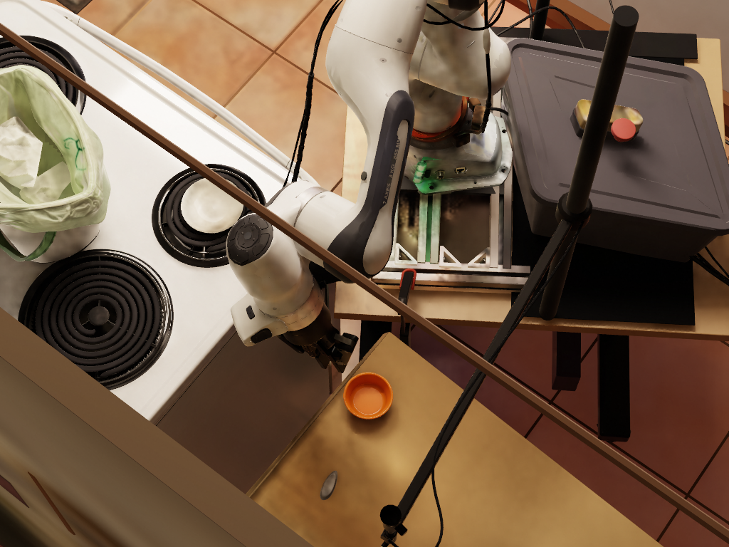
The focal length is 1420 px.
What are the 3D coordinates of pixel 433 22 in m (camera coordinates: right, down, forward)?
(0.102, -0.369, 2.095)

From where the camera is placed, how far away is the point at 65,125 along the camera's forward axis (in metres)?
2.211

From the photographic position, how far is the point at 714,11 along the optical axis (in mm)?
3180

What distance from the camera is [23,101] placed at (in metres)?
2.293

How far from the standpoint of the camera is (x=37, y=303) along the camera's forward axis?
2308 mm

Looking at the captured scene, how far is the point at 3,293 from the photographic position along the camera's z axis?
90.79 inches

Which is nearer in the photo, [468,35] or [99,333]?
[468,35]

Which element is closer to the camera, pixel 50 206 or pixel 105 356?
pixel 50 206

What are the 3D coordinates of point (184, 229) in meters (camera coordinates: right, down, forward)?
(-0.297, -0.072, 2.343)

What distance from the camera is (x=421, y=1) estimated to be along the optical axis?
1.856m

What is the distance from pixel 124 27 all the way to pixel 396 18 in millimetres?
1904

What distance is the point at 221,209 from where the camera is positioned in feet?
7.720

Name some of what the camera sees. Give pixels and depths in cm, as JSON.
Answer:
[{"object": "small orange dish", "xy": [373, 396], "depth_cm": 223.3}, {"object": "oven door", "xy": [137, 58], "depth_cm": 257.3}]

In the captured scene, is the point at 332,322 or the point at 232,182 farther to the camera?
the point at 332,322

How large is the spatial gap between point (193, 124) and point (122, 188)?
16.8 cm

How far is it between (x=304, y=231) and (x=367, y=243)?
0.093 meters

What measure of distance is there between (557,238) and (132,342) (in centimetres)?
69.1

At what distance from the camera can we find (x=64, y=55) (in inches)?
98.05
